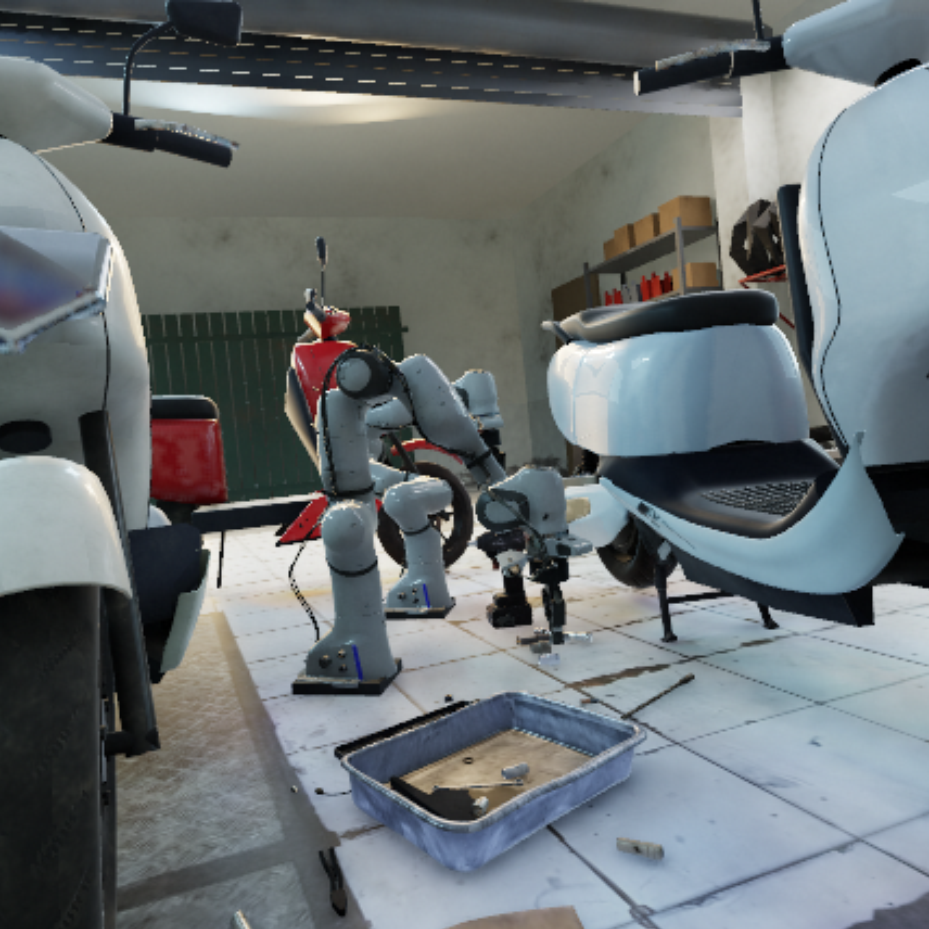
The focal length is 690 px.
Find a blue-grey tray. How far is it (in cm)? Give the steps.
Position in the image: (589, 741)
Edges: (382, 823), (630, 722)
Size in the image = sqrt((630 - 382)^2 + (823 - 722)^2) = 268 px
Real size: about 40.0 cm
Depth = focal length * real size / size in the image = 690 * 40.0 / 268 = 103.0 cm
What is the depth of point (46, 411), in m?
0.76
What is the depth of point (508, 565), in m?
1.33
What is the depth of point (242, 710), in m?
1.44
